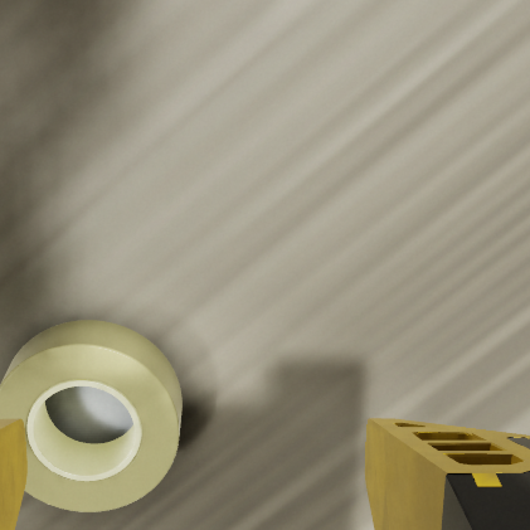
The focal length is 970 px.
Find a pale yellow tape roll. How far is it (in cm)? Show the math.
Pixel: (77, 426)
Endpoints: (50, 327), (133, 502)
Apparent size = sqrt((133 - 50)^2 + (502 - 327)^2) = 194 px
Actual size: about 5.7 cm
Depth = focal length * actual size / apparent size = 970 * 5.7 / 194 = 28.5 cm
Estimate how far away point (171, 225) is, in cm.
28.0
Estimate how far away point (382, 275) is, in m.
0.284
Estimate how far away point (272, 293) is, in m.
0.286
